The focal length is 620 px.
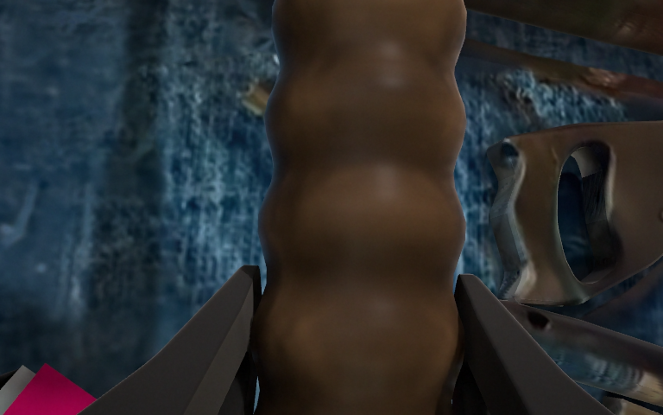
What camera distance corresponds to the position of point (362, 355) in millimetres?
85

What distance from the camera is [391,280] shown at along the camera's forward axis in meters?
0.089

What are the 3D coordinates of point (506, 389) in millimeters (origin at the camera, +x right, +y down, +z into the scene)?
(21, 22, 75)

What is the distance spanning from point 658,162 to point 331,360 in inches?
13.24

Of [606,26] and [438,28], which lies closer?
[438,28]

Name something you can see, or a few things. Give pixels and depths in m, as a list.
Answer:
- handsaw (632, 238): 0.345 m

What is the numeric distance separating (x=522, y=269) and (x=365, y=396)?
25.8 centimetres

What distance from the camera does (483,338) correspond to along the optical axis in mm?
86

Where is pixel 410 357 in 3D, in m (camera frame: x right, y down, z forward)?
(0.011, 0.021, 0.087)

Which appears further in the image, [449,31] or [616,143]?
[616,143]

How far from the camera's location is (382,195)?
89 millimetres

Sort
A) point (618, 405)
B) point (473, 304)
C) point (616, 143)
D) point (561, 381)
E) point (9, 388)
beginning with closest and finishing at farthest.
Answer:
point (561, 381) → point (473, 304) → point (9, 388) → point (618, 405) → point (616, 143)

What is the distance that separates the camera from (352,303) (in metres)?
0.088

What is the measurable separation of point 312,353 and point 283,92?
0.041 metres

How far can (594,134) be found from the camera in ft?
1.153

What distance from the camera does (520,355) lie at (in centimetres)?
7.9

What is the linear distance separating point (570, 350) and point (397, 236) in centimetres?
25.6

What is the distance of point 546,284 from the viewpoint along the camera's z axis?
32.6 centimetres
